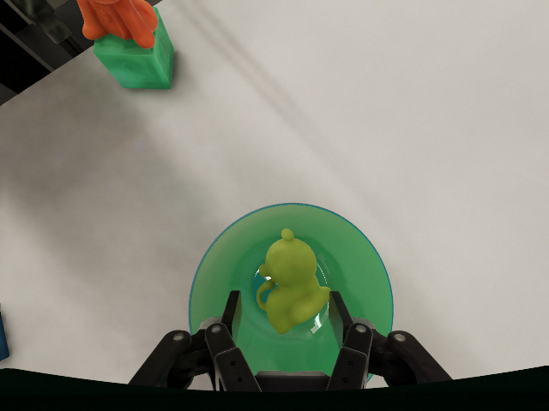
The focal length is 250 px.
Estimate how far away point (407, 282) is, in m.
0.275
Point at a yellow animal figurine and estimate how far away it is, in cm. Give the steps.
Location: (289, 303)
Endpoints: (267, 251), (311, 317)
Size in pixels = √((311 - 267)² + (317 - 251)²) = 79 px
Physical size ≈ 7.1 cm
Distance = focal length × physical size / size in pixels = 250 × 7.1 / 79 = 22.5 cm
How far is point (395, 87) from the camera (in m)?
0.312
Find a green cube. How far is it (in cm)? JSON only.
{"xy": [122, 61], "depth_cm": 24.6}
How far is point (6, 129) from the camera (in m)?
0.271
